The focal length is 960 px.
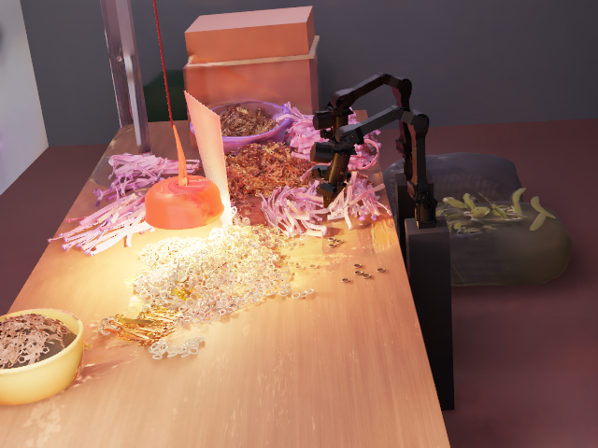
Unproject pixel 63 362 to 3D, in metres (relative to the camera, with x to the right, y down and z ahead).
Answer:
(-0.619, 0.364, 2.530)

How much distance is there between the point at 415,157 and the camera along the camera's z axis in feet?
10.609

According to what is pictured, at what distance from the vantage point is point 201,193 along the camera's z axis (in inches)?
121.92

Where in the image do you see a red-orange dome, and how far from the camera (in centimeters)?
(177,205), 305.8 centimeters

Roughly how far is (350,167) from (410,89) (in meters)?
0.458

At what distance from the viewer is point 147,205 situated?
10.235 ft

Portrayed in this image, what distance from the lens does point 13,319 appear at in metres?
2.640

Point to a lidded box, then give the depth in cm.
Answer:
(249, 39), 414.3 cm

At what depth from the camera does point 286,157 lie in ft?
12.746

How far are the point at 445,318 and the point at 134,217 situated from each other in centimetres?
120.9

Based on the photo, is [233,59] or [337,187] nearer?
[337,187]

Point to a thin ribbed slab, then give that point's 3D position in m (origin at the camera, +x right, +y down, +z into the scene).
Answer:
(206, 119), at (-0.318, -0.356, 3.296)

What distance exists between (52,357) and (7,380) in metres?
0.124

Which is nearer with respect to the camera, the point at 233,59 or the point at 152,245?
the point at 152,245

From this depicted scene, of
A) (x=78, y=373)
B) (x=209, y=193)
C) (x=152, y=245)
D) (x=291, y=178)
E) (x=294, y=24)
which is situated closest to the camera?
(x=78, y=373)

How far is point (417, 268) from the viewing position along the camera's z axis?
3.346 m

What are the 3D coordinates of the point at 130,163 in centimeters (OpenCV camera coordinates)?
(-70.7, -25.3, 404.1)

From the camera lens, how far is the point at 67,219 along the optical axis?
365.7 cm

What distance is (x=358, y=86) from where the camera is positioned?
3547 mm

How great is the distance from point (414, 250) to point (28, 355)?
138.9 cm
